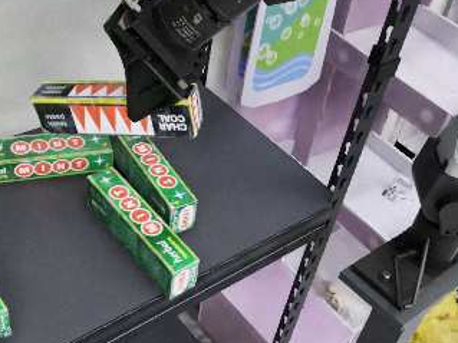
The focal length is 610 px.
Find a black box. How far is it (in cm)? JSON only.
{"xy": [61, 112], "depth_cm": 67.6}
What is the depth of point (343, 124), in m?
1.331
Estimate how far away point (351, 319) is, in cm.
142.0
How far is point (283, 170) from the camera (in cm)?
88.4
